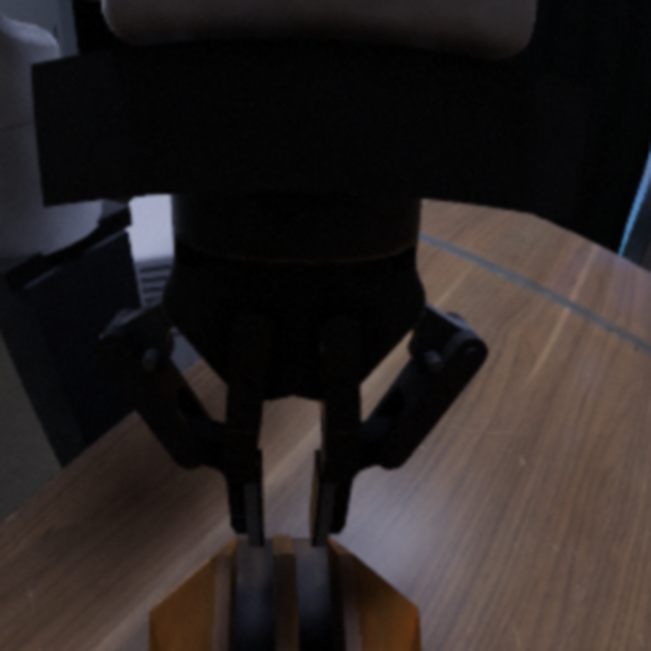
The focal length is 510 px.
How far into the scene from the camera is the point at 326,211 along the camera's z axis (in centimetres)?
12.2

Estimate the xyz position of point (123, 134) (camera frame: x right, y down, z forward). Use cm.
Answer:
(-3.0, -3.2, 7.4)

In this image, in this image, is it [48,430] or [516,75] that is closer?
[516,75]

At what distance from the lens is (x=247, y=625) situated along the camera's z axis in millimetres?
214

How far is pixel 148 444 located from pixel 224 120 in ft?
0.92

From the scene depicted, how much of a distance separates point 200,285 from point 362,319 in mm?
51

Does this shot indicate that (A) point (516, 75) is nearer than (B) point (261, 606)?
Yes

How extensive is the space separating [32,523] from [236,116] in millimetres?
282

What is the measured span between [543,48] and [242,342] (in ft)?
5.88

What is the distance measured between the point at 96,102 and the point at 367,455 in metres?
0.15

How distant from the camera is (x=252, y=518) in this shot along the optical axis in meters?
0.19

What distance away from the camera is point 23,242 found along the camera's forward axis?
0.47 m

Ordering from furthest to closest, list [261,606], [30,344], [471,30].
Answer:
[30,344], [261,606], [471,30]

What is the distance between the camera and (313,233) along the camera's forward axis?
12.4 cm

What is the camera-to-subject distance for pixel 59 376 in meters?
0.54

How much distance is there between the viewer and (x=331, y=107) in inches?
3.00

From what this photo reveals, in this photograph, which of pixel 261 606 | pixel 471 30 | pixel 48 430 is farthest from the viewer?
pixel 48 430

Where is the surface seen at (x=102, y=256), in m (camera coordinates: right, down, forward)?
(-0.244, -0.087, 0.540)

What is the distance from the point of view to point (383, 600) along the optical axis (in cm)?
20.1

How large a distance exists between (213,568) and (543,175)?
0.20 meters

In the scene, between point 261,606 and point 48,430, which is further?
point 48,430

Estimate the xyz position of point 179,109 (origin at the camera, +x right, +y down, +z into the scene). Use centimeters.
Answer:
(-2.1, -3.5, 7.4)

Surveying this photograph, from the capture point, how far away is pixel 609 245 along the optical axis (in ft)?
5.44
